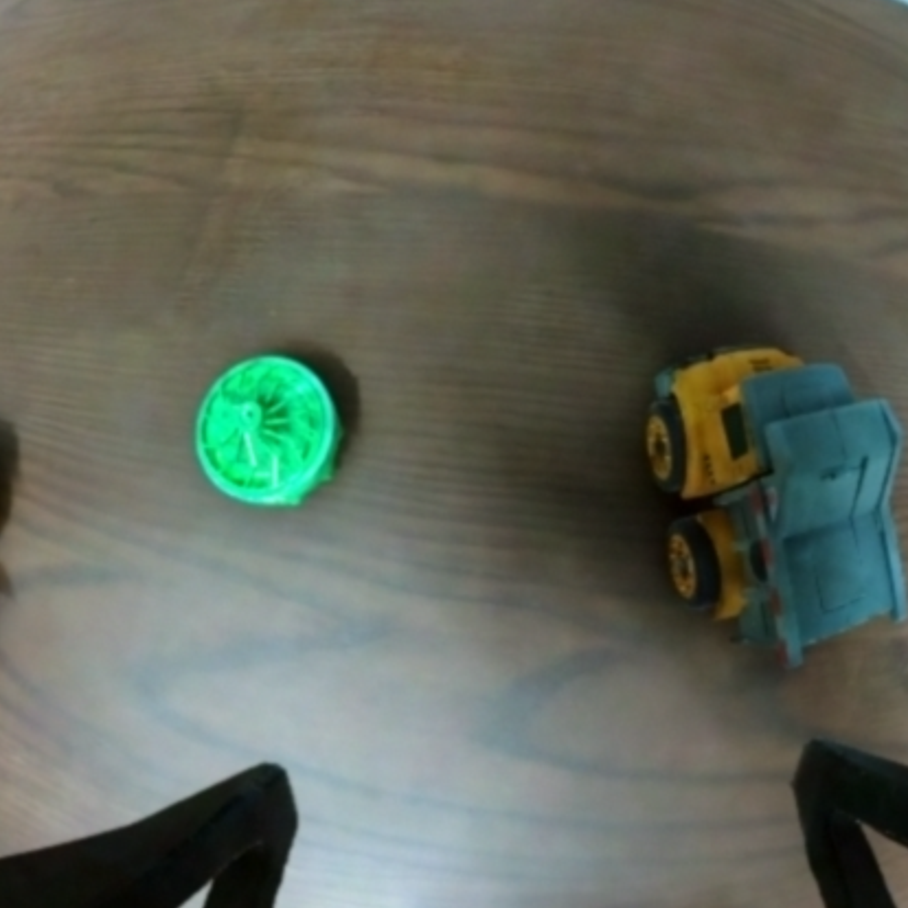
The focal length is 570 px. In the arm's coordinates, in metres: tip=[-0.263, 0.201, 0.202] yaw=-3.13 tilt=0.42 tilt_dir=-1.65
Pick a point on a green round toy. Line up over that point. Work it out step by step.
Green round toy: pixel (270, 415)
Where the gripper would land: (510, 686)
Gap right in the picture ≈ -0.080 m
Gap up in the picture ≈ 0.088 m
Picture right, in the arm's axes = (cos(yaw), sin(yaw)) = (cos(-3.13), sin(-3.13)) = (-1.000, -0.012)
Picture up, in the arm's axes = (-sin(yaw), cos(yaw)) = (0.012, -1.000)
Move = gap right × picture right + gap up × picture up = -0.080 × (-1.000, -0.012) + 0.088 × (0.012, -1.000) = (0.081, -0.087) m
Target = tip + move = (-0.263, 0.201) + (0.081, -0.087) = (-0.182, 0.114) m
Distance to move = √(0.081² + (-0.087)²) = 0.119 m
Lined up to begin with (within 0.02 m)? 0.119 ≥ 0.02, so no
